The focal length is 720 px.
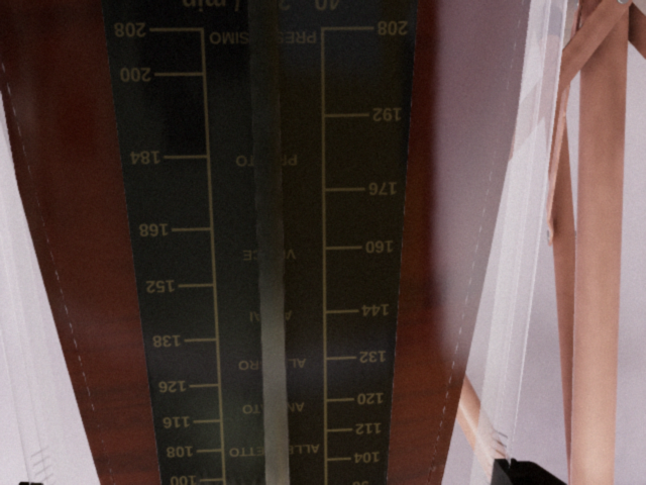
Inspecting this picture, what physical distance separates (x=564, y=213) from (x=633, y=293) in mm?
319

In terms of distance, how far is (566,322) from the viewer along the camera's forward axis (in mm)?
388

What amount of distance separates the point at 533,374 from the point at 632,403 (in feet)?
0.32

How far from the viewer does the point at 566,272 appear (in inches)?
15.64

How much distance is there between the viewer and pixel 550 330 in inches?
27.15

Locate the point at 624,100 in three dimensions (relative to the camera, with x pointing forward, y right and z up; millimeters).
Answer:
(305, 127, 60)

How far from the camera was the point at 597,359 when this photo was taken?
31.5cm

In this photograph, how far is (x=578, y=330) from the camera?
320mm

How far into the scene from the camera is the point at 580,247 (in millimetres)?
315

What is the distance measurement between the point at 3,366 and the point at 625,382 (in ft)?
2.00

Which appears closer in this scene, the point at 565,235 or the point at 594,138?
the point at 594,138

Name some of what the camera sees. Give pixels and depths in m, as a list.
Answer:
- pink tripod music stand (604, 147): 0.305 m

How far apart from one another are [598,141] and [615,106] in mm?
16

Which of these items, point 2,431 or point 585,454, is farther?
point 2,431

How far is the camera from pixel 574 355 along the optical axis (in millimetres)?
324

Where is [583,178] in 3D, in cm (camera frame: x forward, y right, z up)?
(31.1, 11.2, 2.8)

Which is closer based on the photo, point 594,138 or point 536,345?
point 594,138

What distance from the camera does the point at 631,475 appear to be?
2.302 feet
